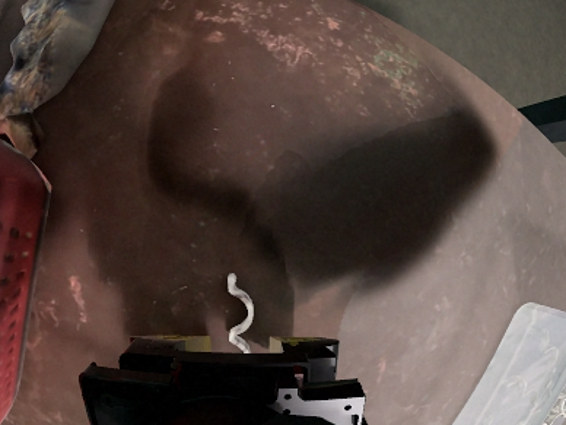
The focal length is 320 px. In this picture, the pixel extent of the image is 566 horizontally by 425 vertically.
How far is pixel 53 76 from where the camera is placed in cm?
15.9

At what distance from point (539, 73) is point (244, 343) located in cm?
141.1

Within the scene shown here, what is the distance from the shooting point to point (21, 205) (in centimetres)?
13.7

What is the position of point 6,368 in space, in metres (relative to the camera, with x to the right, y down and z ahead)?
(-0.189, 0.106, 0.144)

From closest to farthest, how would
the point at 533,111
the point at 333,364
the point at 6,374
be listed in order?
the point at 333,364
the point at 6,374
the point at 533,111

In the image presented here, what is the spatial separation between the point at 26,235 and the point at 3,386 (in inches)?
4.65

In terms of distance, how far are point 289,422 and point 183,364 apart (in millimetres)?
55

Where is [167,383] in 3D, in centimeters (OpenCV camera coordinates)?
(-3.5, 5.3, 8.5)

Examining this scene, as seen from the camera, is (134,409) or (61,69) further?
(61,69)

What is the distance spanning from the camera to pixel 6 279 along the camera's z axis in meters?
0.13

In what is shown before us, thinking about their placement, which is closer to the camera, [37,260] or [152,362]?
[152,362]

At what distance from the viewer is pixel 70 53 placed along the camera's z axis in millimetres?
160

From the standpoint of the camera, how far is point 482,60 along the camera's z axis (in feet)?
2.86

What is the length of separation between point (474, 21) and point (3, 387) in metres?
1.38

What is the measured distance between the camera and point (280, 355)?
0.11m

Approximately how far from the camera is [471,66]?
0.87 metres

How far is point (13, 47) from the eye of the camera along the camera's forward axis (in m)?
0.15

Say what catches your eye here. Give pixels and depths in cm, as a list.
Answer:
- crumpled cloth [59,53]: 15.2 cm
